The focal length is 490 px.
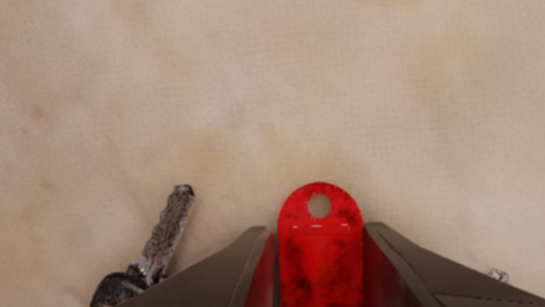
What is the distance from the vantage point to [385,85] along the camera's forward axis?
129mm

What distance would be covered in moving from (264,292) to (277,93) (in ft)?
0.173

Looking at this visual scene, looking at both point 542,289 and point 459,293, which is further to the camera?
point 542,289

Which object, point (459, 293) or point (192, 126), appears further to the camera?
point (192, 126)

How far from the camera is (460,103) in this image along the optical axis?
0.128 m

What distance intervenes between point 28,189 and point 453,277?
0.362 ft

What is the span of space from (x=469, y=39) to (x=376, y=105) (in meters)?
0.030

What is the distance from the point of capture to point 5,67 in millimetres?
134

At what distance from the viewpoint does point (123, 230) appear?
0.134m

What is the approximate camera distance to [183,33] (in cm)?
13.1

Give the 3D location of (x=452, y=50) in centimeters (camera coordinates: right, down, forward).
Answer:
(4.7, -2.7, 12.7)

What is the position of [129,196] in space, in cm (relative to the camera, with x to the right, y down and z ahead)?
(-3.8, 1.2, 13.4)

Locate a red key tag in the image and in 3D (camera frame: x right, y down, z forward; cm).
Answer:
(336, 269), at (1.6, 3.0, 12.6)

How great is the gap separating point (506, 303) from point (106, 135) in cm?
10.4

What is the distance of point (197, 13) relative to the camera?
0.428 ft

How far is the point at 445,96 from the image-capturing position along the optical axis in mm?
128

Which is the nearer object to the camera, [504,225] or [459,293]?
[459,293]

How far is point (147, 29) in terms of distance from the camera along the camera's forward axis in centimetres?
13.1
